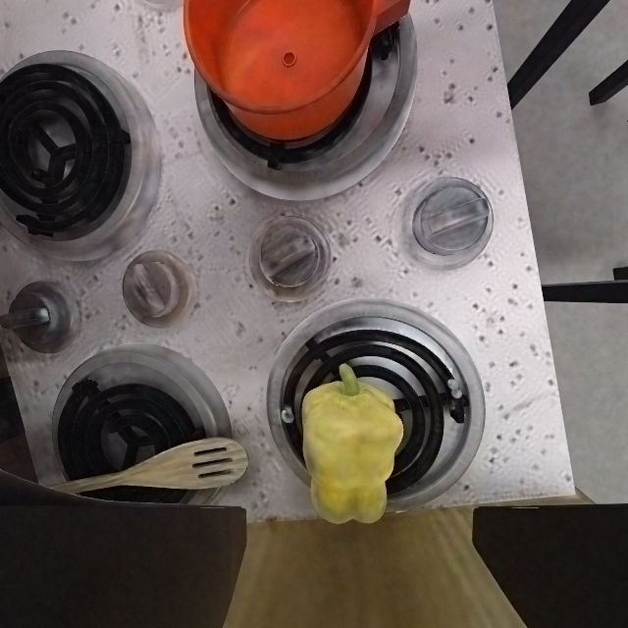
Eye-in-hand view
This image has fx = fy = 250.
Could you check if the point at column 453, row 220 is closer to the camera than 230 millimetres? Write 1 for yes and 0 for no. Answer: 1
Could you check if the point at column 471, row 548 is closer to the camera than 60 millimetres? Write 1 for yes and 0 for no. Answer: 0
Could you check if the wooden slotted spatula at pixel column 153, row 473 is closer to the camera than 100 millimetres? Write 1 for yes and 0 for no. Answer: 0
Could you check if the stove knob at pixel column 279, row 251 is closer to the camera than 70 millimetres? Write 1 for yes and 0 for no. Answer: 0
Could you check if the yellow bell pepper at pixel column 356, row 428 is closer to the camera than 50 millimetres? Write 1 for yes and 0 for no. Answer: 0
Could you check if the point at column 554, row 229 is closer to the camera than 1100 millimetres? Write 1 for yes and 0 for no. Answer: 1
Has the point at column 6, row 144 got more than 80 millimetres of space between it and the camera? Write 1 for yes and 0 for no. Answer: 1
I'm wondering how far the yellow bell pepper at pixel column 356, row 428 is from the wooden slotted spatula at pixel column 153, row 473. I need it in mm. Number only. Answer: 147
